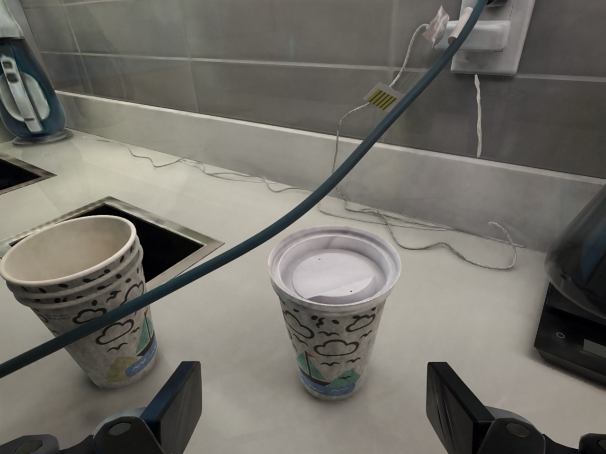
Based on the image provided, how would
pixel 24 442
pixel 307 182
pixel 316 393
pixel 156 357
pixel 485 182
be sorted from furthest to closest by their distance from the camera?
pixel 307 182 > pixel 485 182 > pixel 156 357 > pixel 316 393 > pixel 24 442

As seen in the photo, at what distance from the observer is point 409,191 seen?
20.25 inches

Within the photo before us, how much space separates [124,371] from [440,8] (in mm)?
403

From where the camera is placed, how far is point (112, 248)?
309mm

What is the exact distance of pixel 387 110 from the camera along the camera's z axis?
1.562ft

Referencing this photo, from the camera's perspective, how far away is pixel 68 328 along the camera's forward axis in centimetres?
25.2

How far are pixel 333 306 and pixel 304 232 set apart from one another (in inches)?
3.38

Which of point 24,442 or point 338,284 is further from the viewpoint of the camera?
point 338,284

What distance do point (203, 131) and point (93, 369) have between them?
528mm

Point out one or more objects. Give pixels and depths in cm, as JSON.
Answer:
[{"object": "white lid", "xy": [306, 258], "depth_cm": 28.1}, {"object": "black coffee scale", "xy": [576, 341], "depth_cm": 30.9}, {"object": "dark teal cable", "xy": [97, 324], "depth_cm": 23.5}, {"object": "patterned paper cup", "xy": [324, 336], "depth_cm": 23.4}]

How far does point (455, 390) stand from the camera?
0.11 meters

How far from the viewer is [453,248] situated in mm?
450

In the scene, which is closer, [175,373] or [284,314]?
[175,373]

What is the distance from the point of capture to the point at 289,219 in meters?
0.26

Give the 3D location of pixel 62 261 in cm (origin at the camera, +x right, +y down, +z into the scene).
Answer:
(-20.2, 2.9, 29.6)

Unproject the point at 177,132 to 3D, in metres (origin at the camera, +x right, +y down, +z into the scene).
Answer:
(-0.272, -0.205, 0.762)

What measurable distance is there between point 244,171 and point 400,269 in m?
0.52

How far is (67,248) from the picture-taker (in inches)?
11.69
